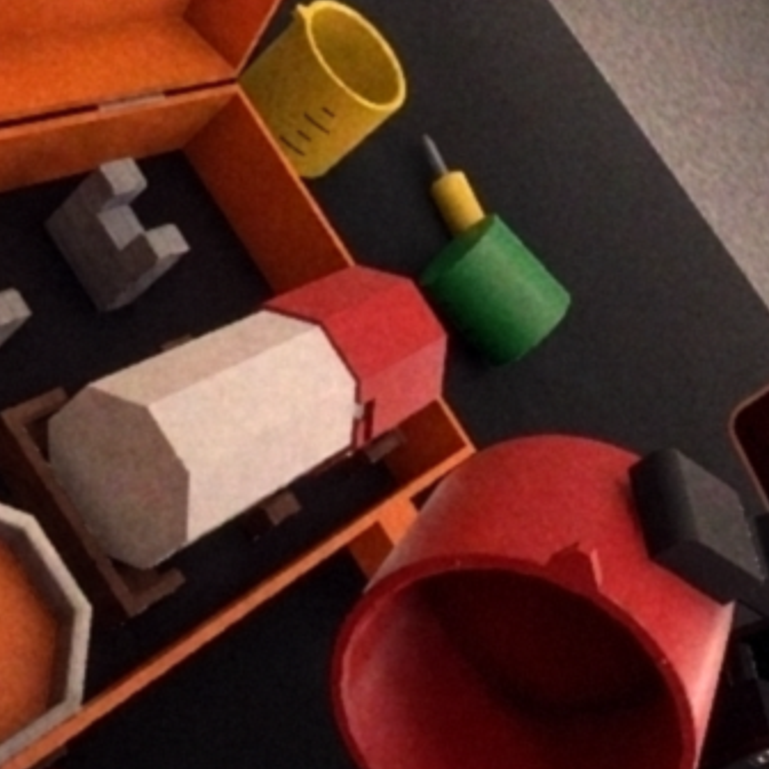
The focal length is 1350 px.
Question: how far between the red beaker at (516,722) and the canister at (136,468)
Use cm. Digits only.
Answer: 13.2

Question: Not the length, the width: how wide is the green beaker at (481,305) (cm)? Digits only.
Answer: 3.9

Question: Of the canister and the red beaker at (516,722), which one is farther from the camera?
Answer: canister

